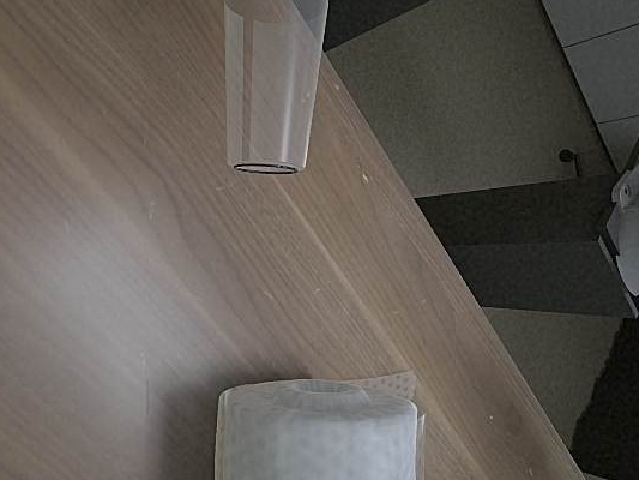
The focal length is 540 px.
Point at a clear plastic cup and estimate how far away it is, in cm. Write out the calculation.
Pixel: (282, 16)
Endpoints: (225, 76), (317, 76)
Span in pixels = 317 - 225 = 92 px
Real span: about 6.0 cm
Distance from the camera = focal length * real span / span in pixels = 540 * 6.0 / 92 = 35.2 cm
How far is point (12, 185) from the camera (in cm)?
29.7
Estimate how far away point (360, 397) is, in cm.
31.7
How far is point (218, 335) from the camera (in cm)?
36.3
